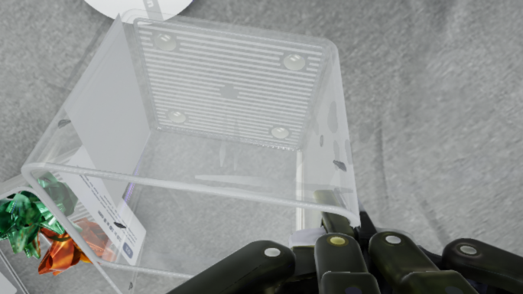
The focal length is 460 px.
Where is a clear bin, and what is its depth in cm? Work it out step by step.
Pixel: (219, 173)
Edge pixels: (48, 126), (353, 174)
Size in pixels = √((353 - 48)² + (174 - 126)²) = 309 px
Real size ≈ 9.1 cm
Distance = focal length × real size / size in pixels = 460 × 9.1 / 309 = 13.5 cm
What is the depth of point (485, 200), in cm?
31.3
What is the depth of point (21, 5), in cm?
27.2
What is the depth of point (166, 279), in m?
0.374
